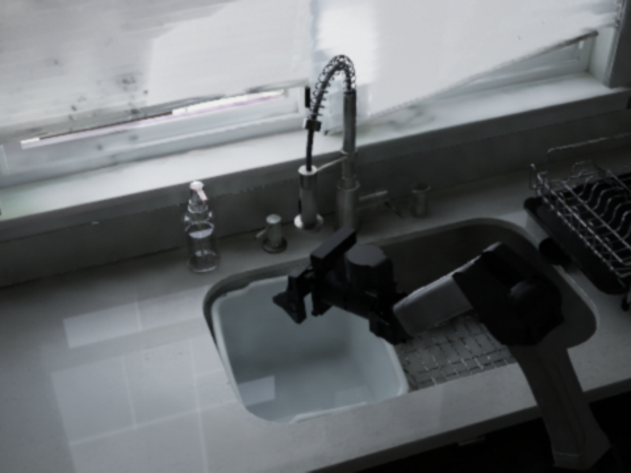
Find the distance between the metal air gap cap at (422, 210) and the silver tap at (345, 193).
0.20m.
Find the distance between the metal dish rack at (626, 308) and the clear soap dispenser bottle at (204, 239).
0.80m.
Find the distance between pixel (551, 379) and pixel (585, 293).
0.59m.
Find the distance between pixel (487, 151) and pixel (410, 188).
0.22m.
Find the distance between pixel (625, 155) and pixel (66, 427).
1.39m.
distance from camera to pixel (625, 155)?
2.14m.
What's the distance to the silver tap at (345, 193) from the camera position?
1.84m.
Along the viewing direction, how far away is the metal air gap cap at (422, 210)?
1.94m.
